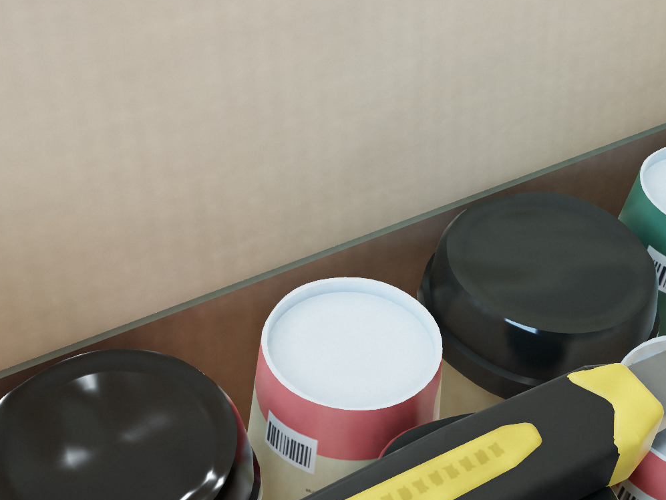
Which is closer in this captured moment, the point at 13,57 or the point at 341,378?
the point at 13,57

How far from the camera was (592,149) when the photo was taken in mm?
436

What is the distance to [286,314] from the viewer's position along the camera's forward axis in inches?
13.89

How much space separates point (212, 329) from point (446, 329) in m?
0.080

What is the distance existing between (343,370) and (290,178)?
0.068 meters

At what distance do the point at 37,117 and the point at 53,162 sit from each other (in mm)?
15

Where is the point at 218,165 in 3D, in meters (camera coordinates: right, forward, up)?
(-0.036, 0.345, 0.027)

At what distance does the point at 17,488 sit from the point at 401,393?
0.114 metres

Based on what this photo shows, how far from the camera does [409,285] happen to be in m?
0.420

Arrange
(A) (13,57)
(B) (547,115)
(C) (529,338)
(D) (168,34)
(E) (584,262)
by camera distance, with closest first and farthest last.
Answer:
(A) (13,57) < (D) (168,34) < (C) (529,338) < (E) (584,262) < (B) (547,115)

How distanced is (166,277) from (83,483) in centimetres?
8.0

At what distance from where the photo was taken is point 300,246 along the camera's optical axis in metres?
0.378

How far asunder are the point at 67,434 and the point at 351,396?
0.084 meters

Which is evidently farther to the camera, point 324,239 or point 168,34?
point 324,239

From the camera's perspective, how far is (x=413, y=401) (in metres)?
0.325

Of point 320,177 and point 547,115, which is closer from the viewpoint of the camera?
point 320,177

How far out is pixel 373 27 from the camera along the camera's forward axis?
353mm

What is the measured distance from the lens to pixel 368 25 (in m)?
0.352

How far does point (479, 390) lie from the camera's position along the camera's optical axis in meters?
0.370

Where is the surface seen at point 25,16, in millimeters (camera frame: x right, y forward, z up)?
(-82, 291, 62)

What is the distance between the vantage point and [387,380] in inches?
13.17

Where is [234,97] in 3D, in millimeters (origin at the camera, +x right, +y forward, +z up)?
(-30, 337, 47)

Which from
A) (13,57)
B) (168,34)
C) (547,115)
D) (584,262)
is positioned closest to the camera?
(13,57)
